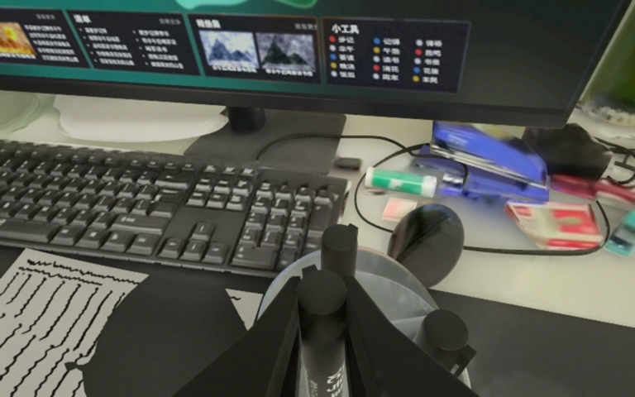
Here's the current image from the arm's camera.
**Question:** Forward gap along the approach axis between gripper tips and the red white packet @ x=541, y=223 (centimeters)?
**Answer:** 18.2 centimeters

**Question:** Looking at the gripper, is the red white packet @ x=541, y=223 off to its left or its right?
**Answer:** right

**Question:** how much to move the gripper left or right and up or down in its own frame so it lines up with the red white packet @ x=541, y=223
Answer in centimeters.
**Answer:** right by 19.5 centimeters / down by 8.6 centimeters

